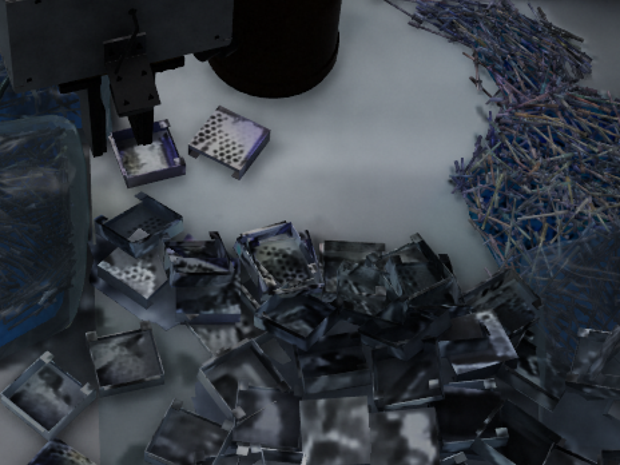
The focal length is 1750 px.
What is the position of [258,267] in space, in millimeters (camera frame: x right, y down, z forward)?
(-34, 23, 1159)

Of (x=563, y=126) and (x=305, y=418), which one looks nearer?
(x=305, y=418)

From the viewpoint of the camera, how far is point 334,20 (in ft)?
4.024

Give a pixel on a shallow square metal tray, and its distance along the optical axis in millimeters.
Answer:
(161, 155), 1221 millimeters

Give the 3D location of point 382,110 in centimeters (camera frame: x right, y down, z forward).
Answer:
(5.2, -8.8, 126.0)

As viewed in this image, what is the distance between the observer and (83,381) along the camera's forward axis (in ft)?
3.649

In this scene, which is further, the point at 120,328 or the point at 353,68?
the point at 353,68

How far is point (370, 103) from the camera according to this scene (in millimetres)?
1263

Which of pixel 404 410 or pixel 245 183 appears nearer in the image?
pixel 404 410

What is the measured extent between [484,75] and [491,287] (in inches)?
7.72

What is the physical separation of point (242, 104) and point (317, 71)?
0.059 meters

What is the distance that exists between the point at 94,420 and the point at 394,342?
195mm

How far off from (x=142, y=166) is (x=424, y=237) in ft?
0.660

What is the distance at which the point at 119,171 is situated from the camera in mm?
1211

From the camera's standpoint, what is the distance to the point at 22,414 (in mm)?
1081

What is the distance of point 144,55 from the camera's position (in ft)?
3.576

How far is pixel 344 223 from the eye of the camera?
3.933 feet

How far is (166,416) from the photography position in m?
1.091
